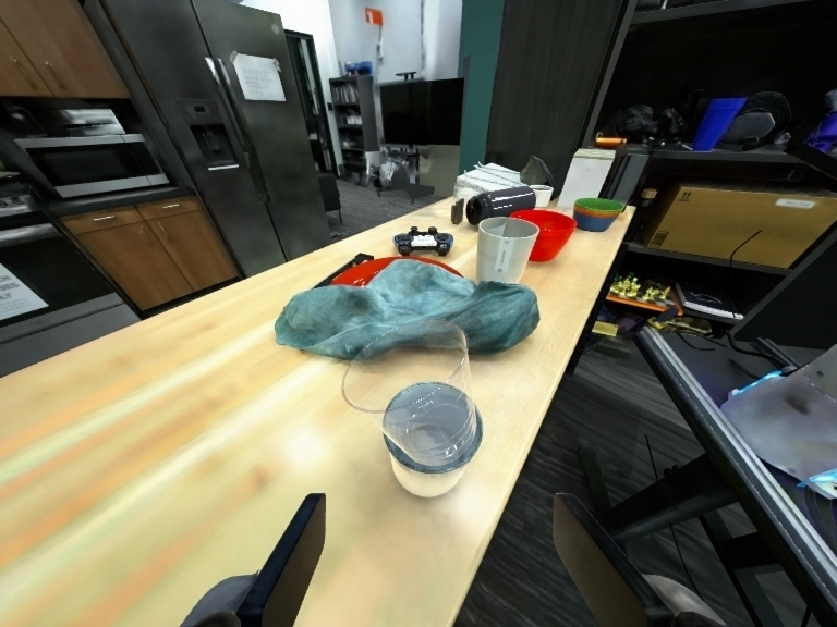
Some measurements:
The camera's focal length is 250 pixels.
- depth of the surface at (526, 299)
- Roughly 0.288 meters.
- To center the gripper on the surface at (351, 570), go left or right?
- Left.
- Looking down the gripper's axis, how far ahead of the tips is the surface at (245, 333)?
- Roughly 0.288 meters.
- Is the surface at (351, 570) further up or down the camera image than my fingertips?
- Down.
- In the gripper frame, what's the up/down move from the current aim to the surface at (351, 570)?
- Down: 0.126 meters.
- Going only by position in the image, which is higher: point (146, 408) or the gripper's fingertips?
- Point (146, 408).
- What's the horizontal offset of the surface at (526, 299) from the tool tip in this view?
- Right: 0.119 meters.
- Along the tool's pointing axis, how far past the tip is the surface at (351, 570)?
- Roughly 0.080 meters.
